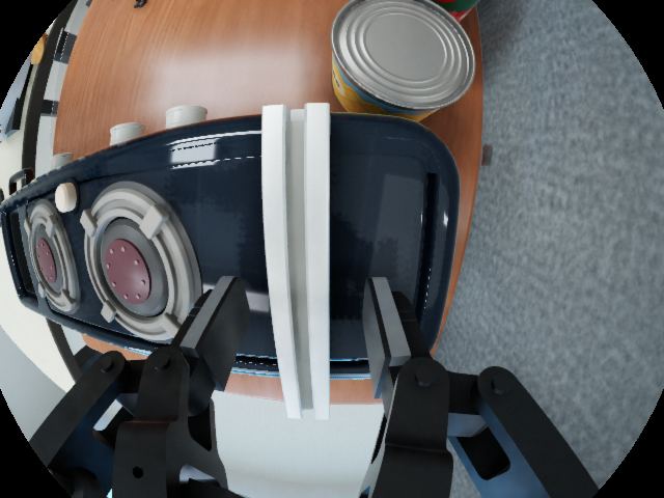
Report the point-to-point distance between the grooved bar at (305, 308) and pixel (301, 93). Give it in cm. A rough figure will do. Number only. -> 13
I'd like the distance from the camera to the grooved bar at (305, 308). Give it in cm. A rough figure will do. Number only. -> 9
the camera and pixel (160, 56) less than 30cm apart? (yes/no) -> yes
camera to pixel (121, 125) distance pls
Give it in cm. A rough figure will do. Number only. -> 10
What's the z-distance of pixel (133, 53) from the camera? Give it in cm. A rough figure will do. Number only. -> 11
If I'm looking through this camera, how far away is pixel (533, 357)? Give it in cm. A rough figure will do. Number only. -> 8
